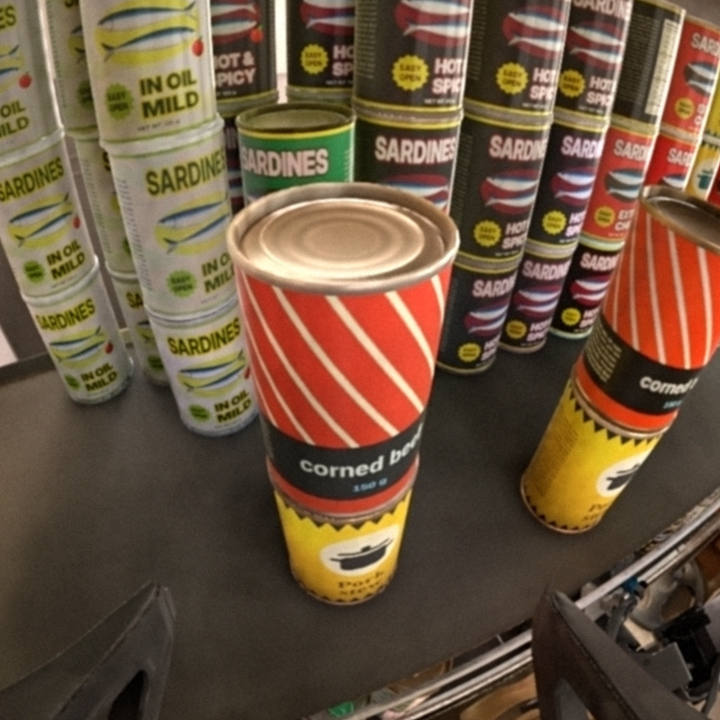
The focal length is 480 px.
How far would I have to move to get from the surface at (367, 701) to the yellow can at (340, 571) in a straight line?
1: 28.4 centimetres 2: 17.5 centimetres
2: 17.5 centimetres

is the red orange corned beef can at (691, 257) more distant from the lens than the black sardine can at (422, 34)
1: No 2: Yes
1: No

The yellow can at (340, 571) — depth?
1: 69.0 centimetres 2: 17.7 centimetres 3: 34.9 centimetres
2: 17.7 centimetres

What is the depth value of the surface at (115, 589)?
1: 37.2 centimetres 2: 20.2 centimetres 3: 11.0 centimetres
2: 20.2 centimetres

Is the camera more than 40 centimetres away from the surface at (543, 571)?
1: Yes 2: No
2: No

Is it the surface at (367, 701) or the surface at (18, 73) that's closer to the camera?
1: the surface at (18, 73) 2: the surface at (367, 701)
1: the surface at (18, 73)

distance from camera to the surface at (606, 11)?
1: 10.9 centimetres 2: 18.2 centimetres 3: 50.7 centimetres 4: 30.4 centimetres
2: 18.2 centimetres

